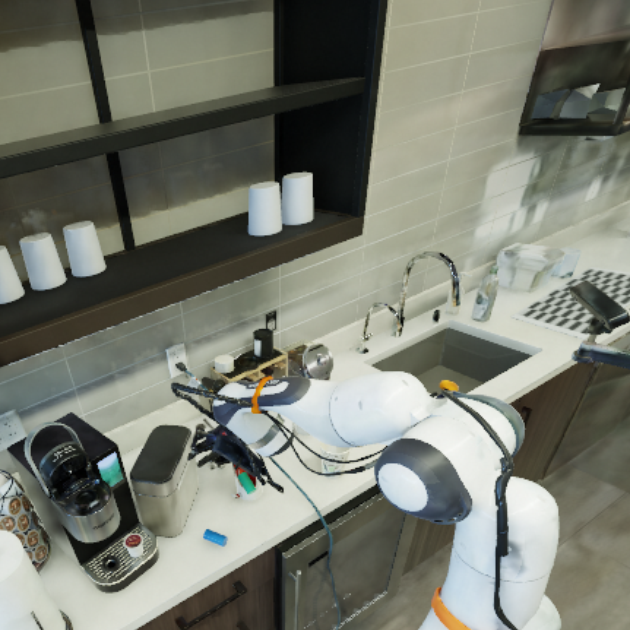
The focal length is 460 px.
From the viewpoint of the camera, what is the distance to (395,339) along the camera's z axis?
7.214 feet

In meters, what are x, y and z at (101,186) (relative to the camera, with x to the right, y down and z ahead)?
(-0.563, -0.313, 1.192)

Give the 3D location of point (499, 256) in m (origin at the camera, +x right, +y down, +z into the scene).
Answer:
(0.745, -0.175, 2.661)

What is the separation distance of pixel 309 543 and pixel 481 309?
1.403m

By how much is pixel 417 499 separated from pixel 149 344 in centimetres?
105.4

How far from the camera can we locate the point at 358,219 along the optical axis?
1412mm

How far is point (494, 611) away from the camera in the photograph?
24.84 inches

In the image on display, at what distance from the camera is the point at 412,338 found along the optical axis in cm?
222.3

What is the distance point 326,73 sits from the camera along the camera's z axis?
1.393 m

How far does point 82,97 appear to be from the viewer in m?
1.118

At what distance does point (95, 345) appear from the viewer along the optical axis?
1.270 metres

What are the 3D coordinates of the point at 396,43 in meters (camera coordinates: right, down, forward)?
(0.161, -0.746, 1.800)

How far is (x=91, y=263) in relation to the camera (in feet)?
3.599

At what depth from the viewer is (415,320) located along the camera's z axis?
7.754 feet
